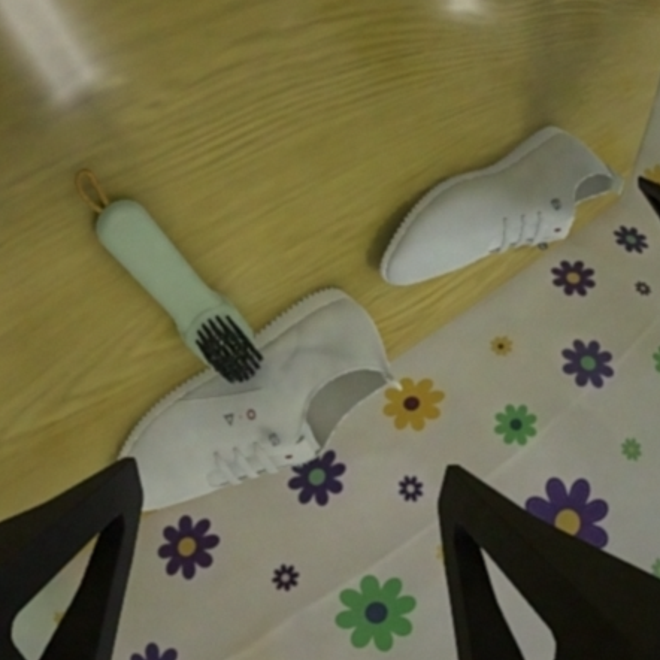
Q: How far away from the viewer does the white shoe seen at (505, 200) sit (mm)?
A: Estimated at 369 millimeters.
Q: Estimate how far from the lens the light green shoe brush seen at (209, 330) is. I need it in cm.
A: I'd say 30.1 centimeters.
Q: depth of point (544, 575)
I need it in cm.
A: It's 6.3 centimeters away.
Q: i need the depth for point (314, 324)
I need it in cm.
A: Around 36.1 centimeters.
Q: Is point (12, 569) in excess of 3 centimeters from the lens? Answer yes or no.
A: yes
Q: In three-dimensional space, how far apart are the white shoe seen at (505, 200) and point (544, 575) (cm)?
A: approx 35.5 centimeters
